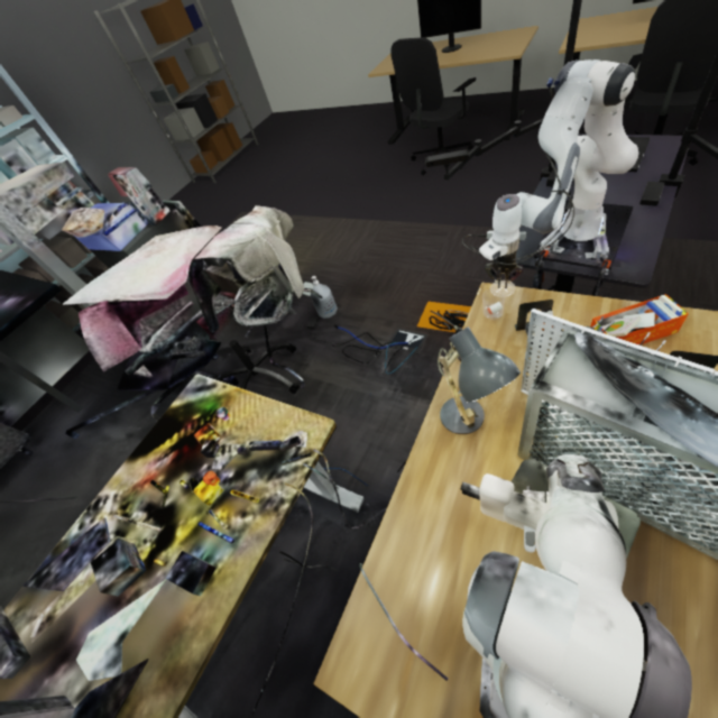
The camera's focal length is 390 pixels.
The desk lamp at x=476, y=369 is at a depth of 3 feet.
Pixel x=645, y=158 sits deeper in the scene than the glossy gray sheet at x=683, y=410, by 4 feet.
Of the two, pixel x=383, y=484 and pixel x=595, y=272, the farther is pixel x=383, y=484.
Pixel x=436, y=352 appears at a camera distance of 8 feet.
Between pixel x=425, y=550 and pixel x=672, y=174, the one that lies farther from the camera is pixel x=672, y=174.
